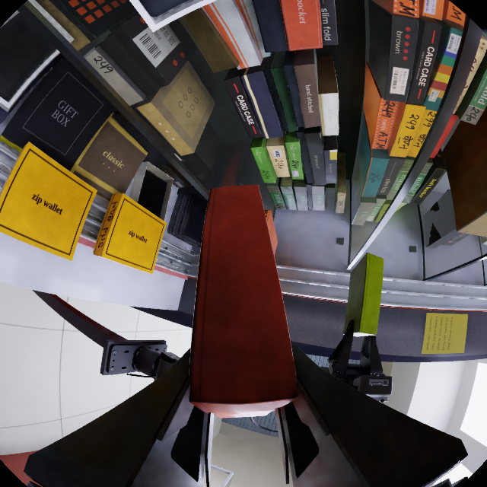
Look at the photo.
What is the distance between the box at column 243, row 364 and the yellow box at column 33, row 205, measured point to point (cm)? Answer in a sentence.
In the real scene, the box at column 243, row 364 and the yellow box at column 33, row 205 are separated by 28.5 centimeters, point to point.
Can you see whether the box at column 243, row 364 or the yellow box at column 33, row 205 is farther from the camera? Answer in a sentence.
Measured from the camera, the farther of the box at column 243, row 364 and the yellow box at column 33, row 205 is the yellow box.
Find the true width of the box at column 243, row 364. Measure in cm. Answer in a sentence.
The estimated width of the box at column 243, row 364 is 2.9 centimeters.
